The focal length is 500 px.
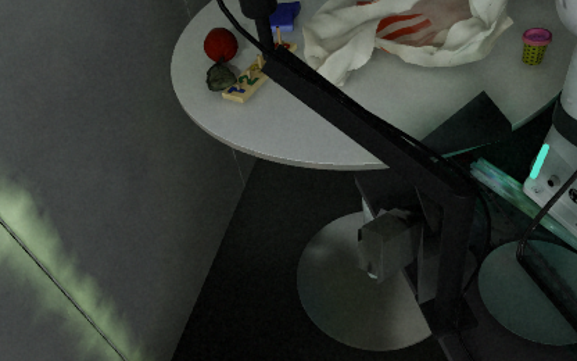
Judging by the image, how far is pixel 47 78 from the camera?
3.722 ft

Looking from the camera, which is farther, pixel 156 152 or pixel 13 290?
pixel 156 152

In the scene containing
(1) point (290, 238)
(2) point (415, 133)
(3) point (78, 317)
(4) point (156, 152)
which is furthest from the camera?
(1) point (290, 238)

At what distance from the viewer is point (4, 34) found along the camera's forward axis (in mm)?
1014

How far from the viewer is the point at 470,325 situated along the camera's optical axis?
0.685 metres

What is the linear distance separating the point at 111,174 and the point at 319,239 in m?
0.951

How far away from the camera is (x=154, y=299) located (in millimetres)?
1661

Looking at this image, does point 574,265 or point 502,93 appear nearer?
point 574,265

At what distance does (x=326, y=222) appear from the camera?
213.3cm

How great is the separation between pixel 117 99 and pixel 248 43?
448mm

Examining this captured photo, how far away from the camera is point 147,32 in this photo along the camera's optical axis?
149.4 centimetres

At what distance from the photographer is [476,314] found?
0.706m

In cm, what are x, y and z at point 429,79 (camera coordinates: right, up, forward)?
(27.6, 19.7, 97.1)

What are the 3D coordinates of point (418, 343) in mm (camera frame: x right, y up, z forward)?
(444, -558, 1708)

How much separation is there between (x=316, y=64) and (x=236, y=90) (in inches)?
6.88

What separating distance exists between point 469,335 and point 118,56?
1.139 m

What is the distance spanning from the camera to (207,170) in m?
1.958
